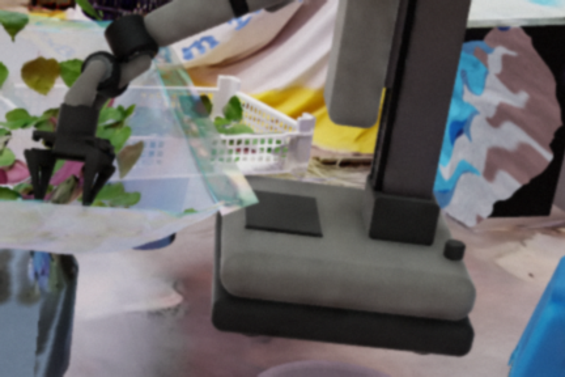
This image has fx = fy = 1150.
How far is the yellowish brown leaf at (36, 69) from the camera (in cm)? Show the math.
True size ≈ 6.2 cm
Opposite edges: (23, 62), (54, 80)
Apparent size = √((54 − 23)² + (80 − 62)²) = 36 px
Distance from the camera = focal length × true size / apparent size = 1150 × 6.2 / 36 = 198.1 cm
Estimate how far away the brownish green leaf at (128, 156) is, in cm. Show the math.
True size ≈ 5.9 cm
Opposite edges: (117, 168), (143, 142)
Apparent size = √((143 − 117)² + (168 − 142)²) = 37 px
Distance from the camera = focal length × true size / apparent size = 1150 × 5.9 / 37 = 183.4 cm
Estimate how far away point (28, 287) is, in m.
1.808
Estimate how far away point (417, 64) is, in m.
2.137
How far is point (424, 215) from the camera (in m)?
2.212
